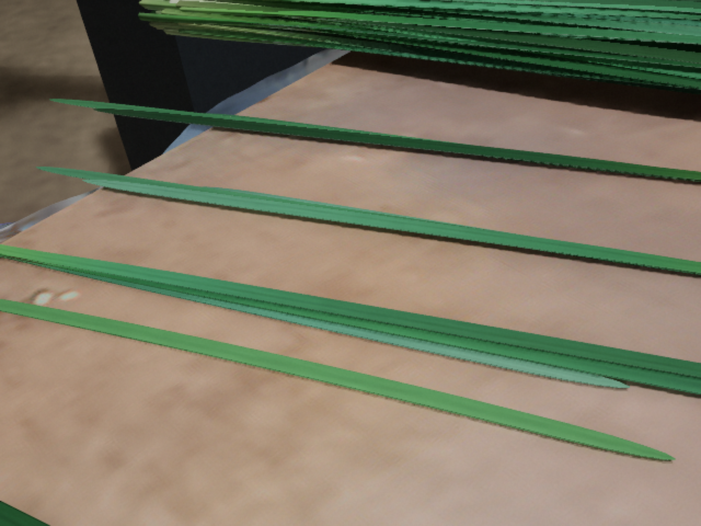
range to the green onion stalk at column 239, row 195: 295 mm
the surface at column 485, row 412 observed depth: 217 mm
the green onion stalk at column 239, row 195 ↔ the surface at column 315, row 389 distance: 90 mm
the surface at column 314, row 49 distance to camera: 673 mm
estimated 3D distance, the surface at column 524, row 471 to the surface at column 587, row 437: 18 mm
